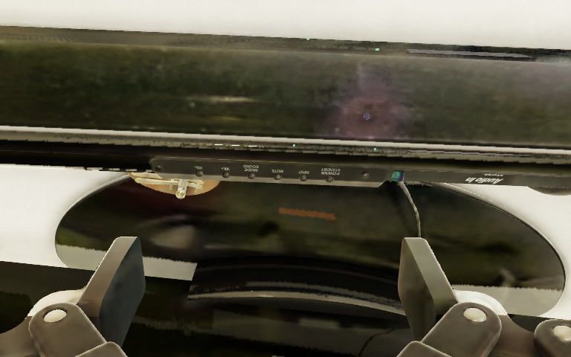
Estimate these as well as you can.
the black soundbar at (451, 108) lateral side vs the fingertips = right
TCP line-up move for the spot at pixel (359, 297) (centimetres; use signs: + is right and up) = (+5.5, -11.7)
shift to point the gripper at the spot at pixel (267, 320) (centimetres; count right and up as positive) = (-0.8, -12.9)
EE-frame delta to the spot at pixel (271, 47) (centimetres; count right and up and forward as positive) = (-0.3, +5.3, +10.3)
hand-cam up/down offset from the gripper axis to the black soundbar at (451, 108) (centimetres; use signs: + is up) = +2.8
the black soundbar at (451, 108) distance from lens (centimetres) = 23.5
jaw tips to the spot at pixel (359, 297) forward along the approach axis (centimetres) = 12.6
